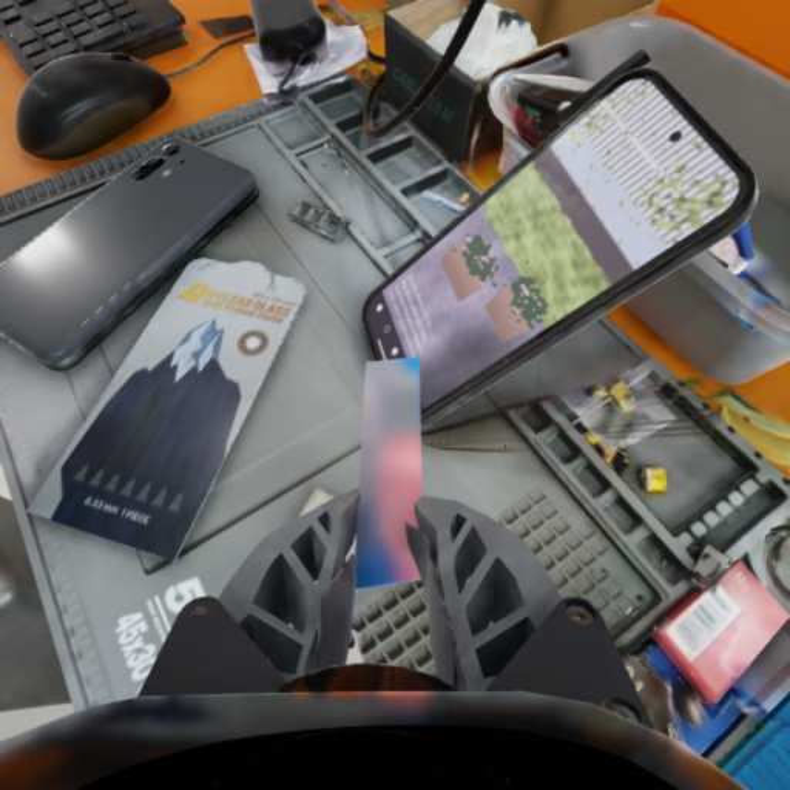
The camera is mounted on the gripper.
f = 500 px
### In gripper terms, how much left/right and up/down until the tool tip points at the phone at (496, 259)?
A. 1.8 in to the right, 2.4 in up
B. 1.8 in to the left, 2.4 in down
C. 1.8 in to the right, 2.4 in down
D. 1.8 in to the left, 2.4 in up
A.

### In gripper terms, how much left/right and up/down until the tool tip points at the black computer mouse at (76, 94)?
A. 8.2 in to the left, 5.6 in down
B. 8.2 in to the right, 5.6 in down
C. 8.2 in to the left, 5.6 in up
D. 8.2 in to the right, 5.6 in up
C.

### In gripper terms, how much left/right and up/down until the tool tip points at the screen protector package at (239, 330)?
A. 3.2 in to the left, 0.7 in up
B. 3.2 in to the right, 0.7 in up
A.

